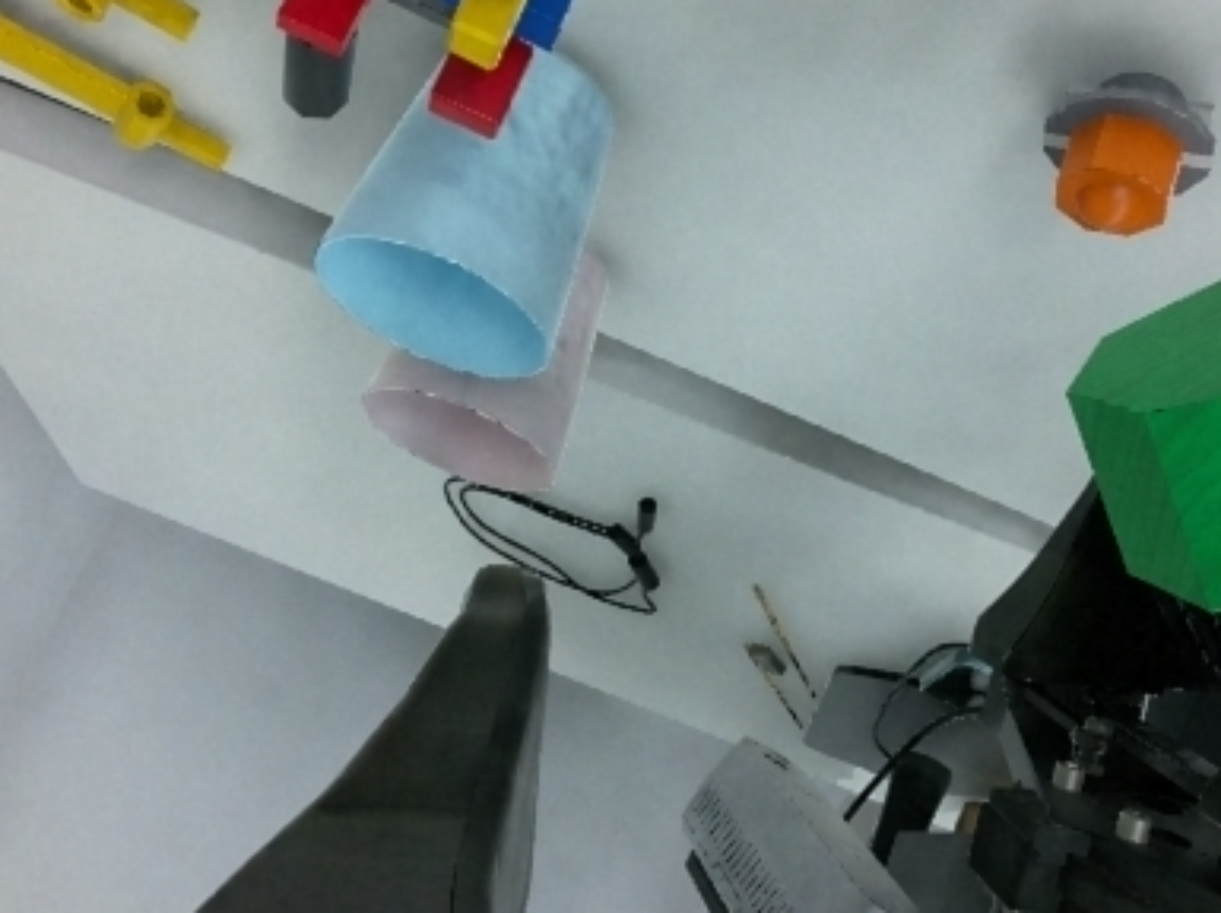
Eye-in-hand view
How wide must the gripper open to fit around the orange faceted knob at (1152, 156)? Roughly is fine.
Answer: 4 centimeters
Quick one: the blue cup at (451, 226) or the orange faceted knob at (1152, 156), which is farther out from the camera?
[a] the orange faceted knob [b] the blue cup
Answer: [b] the blue cup
